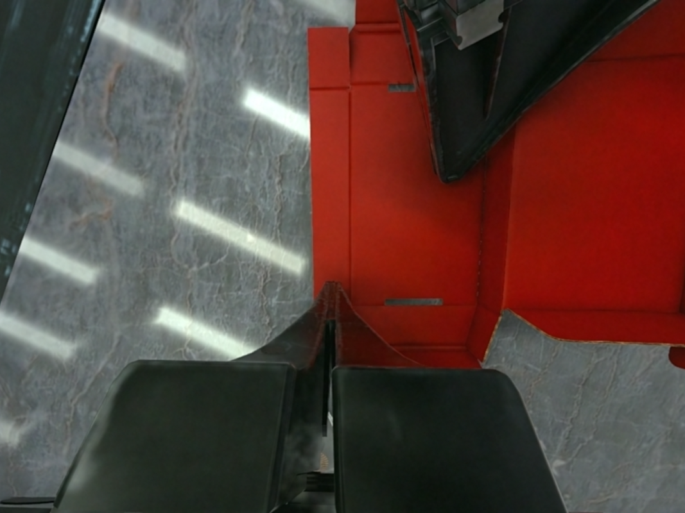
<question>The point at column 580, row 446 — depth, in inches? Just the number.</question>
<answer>6.7</answer>
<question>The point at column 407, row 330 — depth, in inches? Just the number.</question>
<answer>6.2</answer>
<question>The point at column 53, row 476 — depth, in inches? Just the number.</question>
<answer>6.9</answer>
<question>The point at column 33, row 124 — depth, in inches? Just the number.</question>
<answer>5.8</answer>
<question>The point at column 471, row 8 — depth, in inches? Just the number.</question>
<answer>2.1</answer>
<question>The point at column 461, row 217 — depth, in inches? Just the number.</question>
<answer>5.9</answer>
